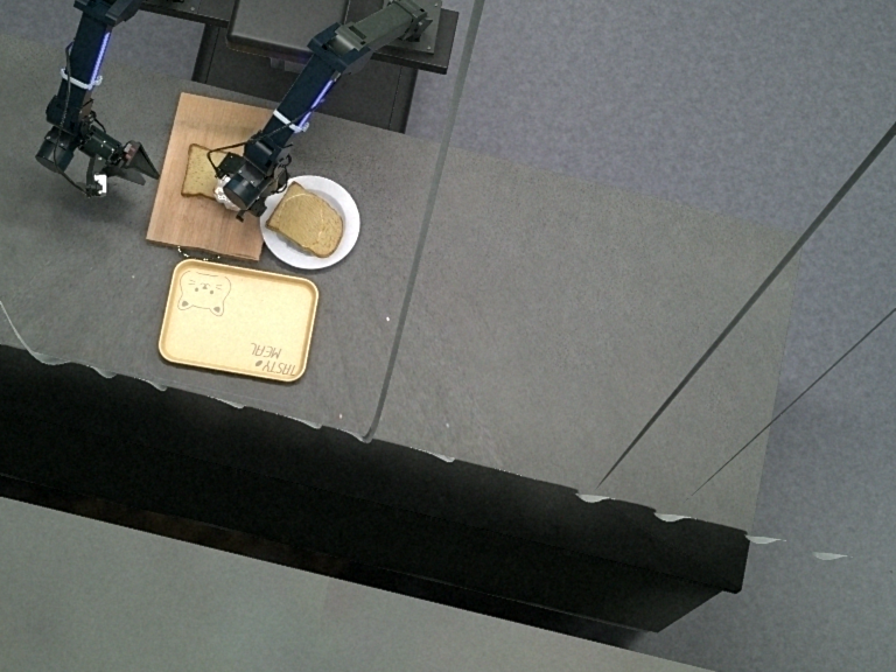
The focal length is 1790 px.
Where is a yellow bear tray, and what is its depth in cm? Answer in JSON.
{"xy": [197, 291], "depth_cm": 362.0}
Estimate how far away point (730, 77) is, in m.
4.775
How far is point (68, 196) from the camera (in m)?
3.655
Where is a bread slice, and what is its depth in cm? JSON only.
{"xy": [308, 226], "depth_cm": 365.1}
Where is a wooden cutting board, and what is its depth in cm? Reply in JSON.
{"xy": [202, 116], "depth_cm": 371.7}
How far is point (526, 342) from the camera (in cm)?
365.9
